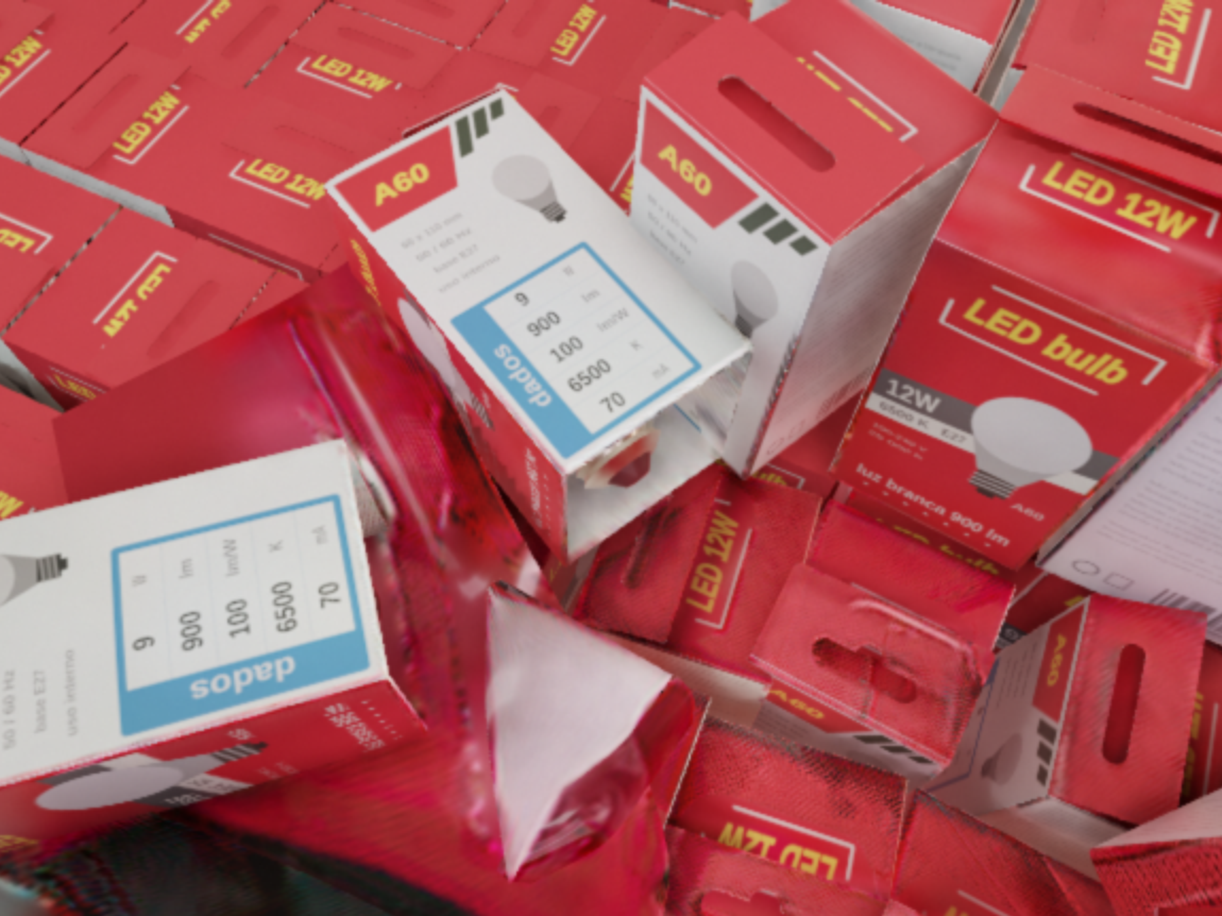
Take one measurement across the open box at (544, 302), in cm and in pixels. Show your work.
Physical size ≈ 12.3 cm
Edges: (417, 123), (677, 487)
Size in pixels = √((677 - 417)² + (487 - 123)²) = 447 px
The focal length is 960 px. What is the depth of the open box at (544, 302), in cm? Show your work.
Depth = focal length × physical size / size in pixels = 960 × 12.3 / 447 = 26.4 cm
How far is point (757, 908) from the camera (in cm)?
22.8
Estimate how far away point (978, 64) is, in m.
0.226
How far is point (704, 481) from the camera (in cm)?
28.2
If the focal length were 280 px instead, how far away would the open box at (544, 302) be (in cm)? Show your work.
Depth = focal length × physical size / size in pixels = 280 × 12.3 / 447 = 7.7 cm
